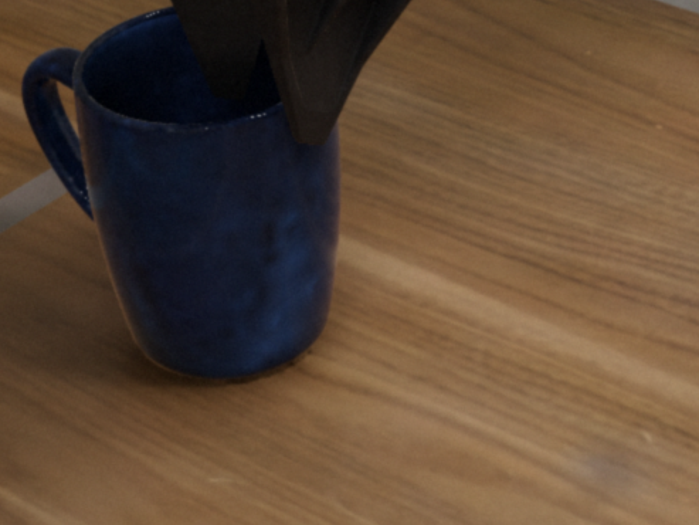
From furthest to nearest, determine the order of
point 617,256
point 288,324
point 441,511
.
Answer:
point 617,256, point 288,324, point 441,511

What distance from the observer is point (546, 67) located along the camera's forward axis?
0.986 metres

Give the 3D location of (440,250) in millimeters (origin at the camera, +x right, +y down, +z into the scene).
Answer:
(33, -4, 881)

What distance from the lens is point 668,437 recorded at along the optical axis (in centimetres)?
78.3

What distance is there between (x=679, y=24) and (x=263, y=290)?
29.0 cm

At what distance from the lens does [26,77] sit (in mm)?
834

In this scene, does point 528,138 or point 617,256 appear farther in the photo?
point 528,138

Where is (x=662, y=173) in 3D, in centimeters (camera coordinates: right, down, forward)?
(11.7, -3.3, 91.4)

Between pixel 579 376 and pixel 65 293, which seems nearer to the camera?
pixel 579 376

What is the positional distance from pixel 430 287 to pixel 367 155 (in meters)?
0.094

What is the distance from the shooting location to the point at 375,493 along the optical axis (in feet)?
2.523

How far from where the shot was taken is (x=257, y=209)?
0.775 m

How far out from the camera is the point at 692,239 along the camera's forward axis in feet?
2.875

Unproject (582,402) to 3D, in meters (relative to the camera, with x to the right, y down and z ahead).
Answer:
(0.076, 0.046, 0.801)

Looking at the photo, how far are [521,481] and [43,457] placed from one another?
15.5 centimetres

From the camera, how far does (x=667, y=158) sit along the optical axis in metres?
0.923

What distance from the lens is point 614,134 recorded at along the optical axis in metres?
0.940

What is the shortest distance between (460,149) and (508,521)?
0.221m

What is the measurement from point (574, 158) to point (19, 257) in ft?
0.696

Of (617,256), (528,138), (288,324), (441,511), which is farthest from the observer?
(528,138)

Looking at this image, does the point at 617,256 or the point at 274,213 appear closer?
the point at 274,213

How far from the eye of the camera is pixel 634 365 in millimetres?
816

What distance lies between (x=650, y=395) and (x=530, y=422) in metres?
0.041
